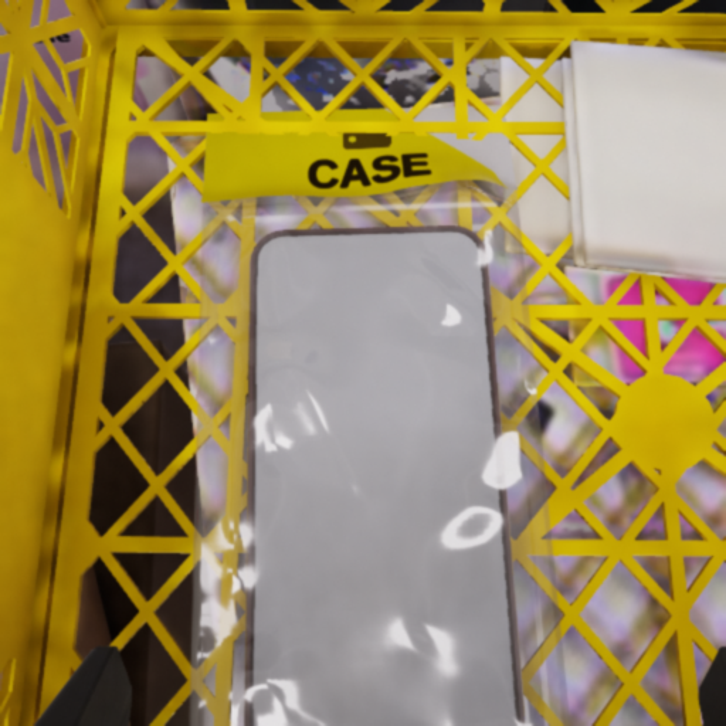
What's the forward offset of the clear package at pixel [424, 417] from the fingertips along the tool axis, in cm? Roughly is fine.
10 centimeters
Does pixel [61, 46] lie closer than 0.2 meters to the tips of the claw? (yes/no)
no
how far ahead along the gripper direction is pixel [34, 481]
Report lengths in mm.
89 millimeters
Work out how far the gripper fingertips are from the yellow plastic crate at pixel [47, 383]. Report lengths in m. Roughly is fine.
0.16 meters
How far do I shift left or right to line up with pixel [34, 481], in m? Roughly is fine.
0.10 meters left
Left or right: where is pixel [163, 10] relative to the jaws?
left
